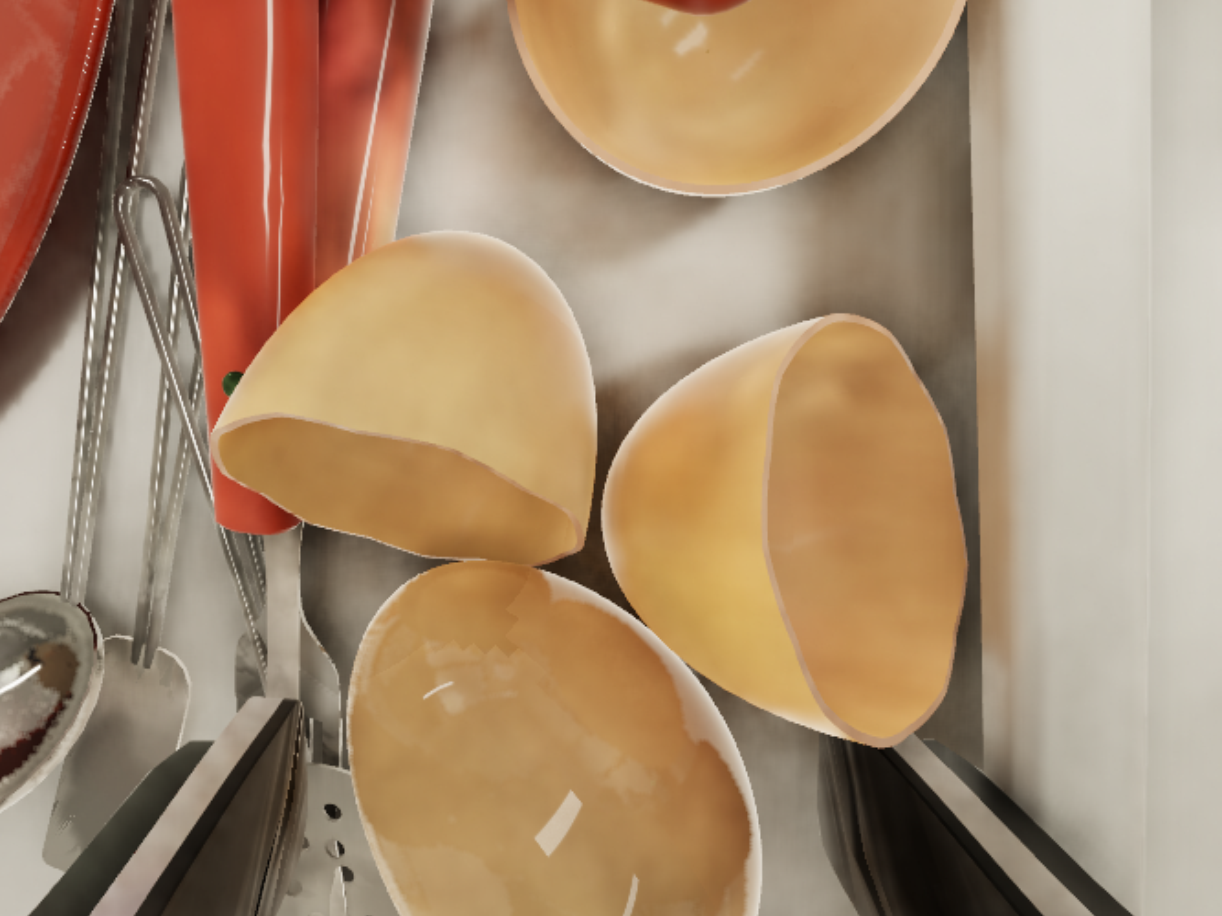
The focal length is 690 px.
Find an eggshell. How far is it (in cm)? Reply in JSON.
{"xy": [370, 385], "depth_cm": 6.6}
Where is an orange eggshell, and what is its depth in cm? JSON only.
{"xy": [860, 539], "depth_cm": 9.4}
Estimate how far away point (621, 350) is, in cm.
10.5
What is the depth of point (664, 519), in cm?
7.0
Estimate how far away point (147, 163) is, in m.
0.115
